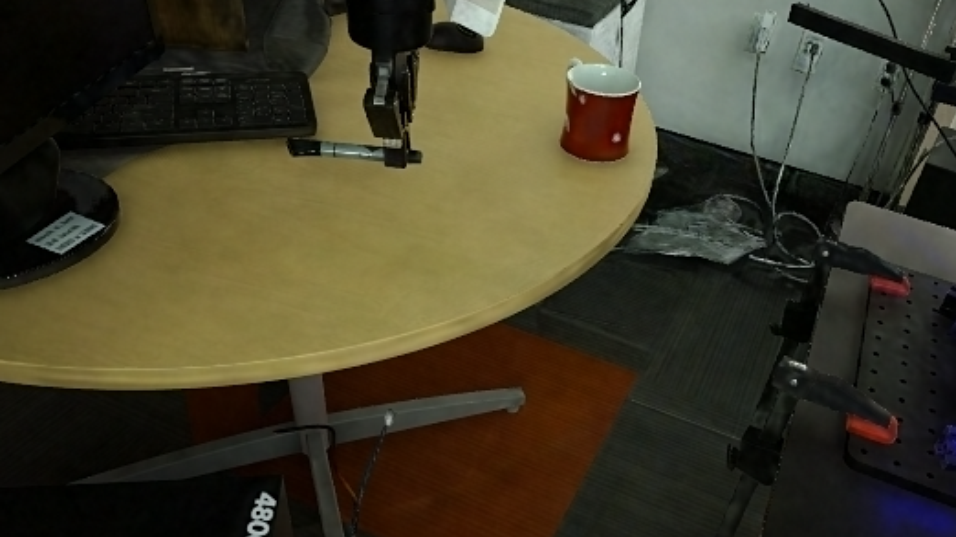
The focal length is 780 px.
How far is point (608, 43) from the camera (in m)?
2.072
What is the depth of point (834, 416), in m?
0.648
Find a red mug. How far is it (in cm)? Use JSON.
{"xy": [596, 123], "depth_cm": 94.1}
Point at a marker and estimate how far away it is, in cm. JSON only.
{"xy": [374, 154], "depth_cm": 77.3}
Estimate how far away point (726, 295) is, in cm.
201.4
